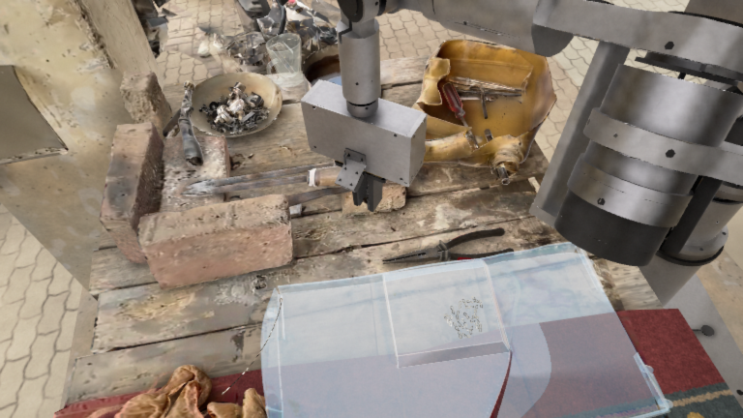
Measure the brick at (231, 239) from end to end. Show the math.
True size ≈ 21.0 cm
Edge pixels: (143, 254), (292, 230)
Size in pixels = √((292 − 143)² + (254 − 230)²) = 151 px
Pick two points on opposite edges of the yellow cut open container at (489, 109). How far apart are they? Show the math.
True size ≈ 23.1 cm
Edge pixels: (421, 94), (543, 121)
Size in pixels = √((543 − 421)² + (121 − 94)²) = 125 px
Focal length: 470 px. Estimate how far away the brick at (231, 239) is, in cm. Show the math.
Distance from the camera = focal length × true size ÷ size in pixels = 470 × 21.0 ÷ 151 = 65.4 cm
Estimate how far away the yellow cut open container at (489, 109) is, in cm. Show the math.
Distance from the camera = focal length × true size ÷ size in pixels = 470 × 23.1 ÷ 125 = 86.9 cm
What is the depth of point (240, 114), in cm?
93.8
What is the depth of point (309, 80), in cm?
97.9
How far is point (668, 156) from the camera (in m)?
0.236
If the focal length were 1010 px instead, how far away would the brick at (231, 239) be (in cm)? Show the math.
Distance from the camera = focal length × true size ÷ size in pixels = 1010 × 21.0 ÷ 151 = 140.5 cm
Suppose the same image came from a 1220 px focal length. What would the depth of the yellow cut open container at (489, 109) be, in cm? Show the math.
Distance from the camera = focal length × true size ÷ size in pixels = 1220 × 23.1 ÷ 125 = 225.5 cm
